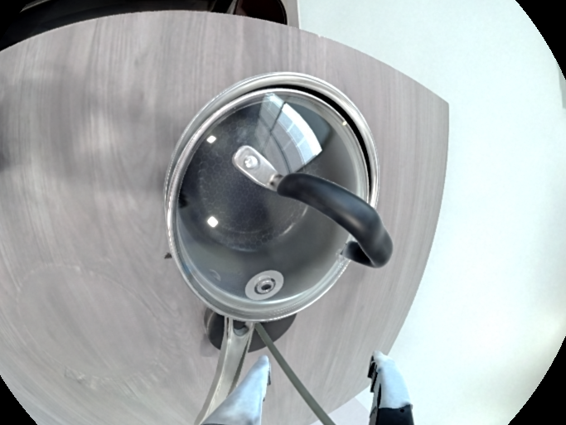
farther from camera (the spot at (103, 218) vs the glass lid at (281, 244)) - The spot at (103, 218)
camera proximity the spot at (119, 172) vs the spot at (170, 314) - The spot at (119, 172)
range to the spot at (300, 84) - 4.4 inches
